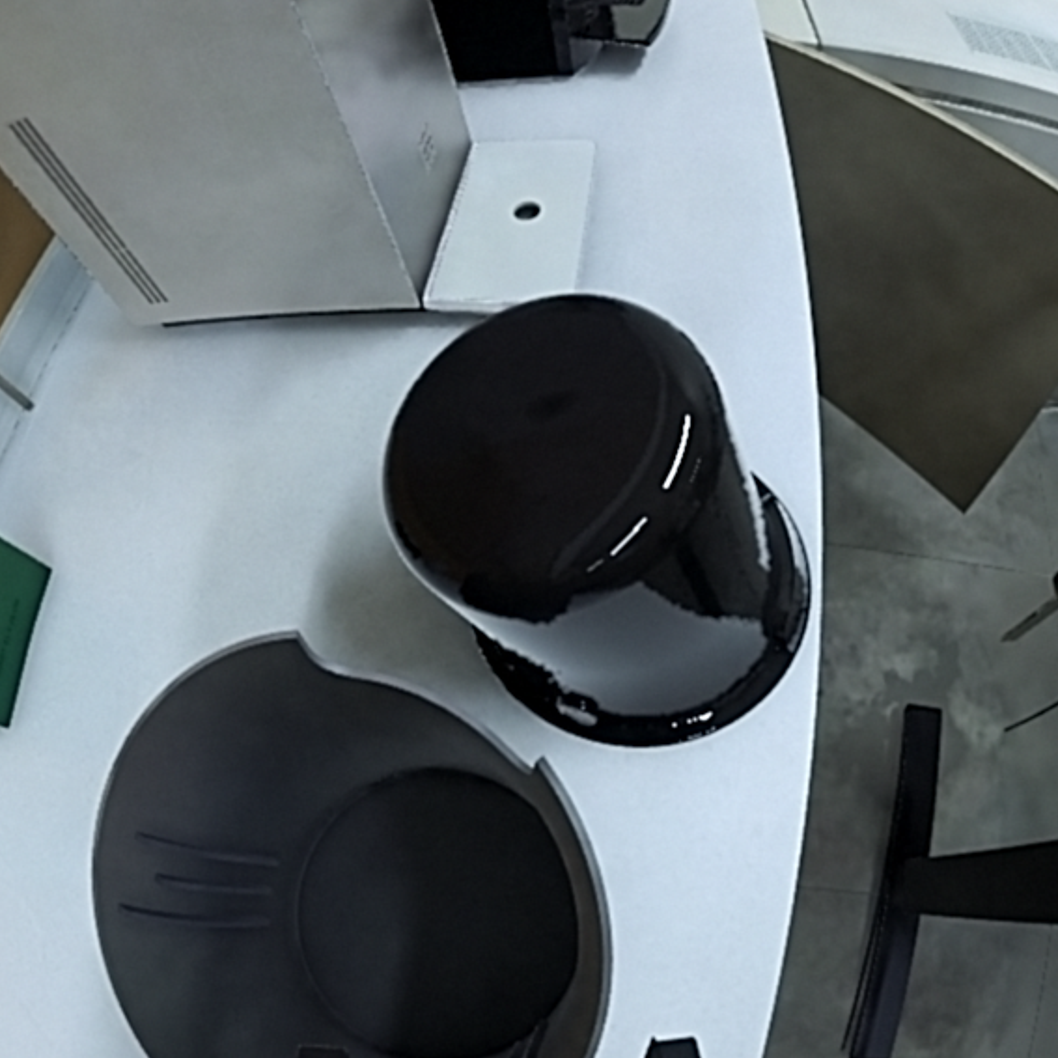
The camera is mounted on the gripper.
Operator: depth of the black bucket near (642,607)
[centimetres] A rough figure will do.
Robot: The camera is 24 centimetres from the black bucket near (642,607).
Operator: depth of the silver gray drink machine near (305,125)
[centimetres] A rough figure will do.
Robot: The camera is 31 centimetres from the silver gray drink machine near (305,125).
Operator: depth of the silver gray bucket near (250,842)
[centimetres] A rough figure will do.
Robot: The camera is 29 centimetres from the silver gray bucket near (250,842).
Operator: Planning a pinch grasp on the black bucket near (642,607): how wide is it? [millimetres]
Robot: Somewhere near 113 millimetres.
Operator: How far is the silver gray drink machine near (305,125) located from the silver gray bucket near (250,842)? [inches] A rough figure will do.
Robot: About 13 inches apart.
